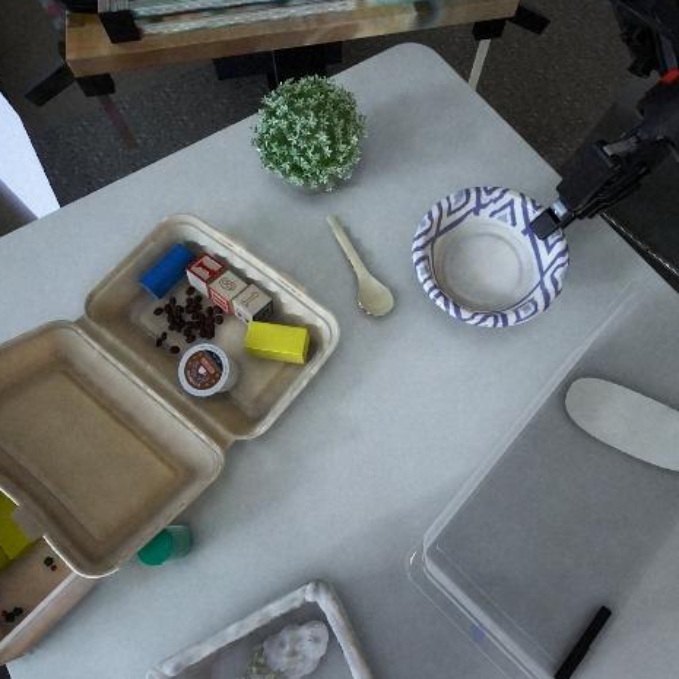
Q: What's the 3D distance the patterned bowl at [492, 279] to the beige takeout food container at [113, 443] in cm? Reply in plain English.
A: roughly 40.0 cm
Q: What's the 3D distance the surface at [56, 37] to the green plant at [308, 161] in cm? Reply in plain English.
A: roughly 177.9 cm
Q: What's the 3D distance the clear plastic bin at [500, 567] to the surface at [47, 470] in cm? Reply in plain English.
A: roughly 40.9 cm
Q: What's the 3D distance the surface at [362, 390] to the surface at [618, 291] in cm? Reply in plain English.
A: roughly 31.7 cm
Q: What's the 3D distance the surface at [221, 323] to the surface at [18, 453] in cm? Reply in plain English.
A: roughly 21.3 cm
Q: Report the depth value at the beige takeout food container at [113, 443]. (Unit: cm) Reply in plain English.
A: It's roughly 44.1 cm from the lens.
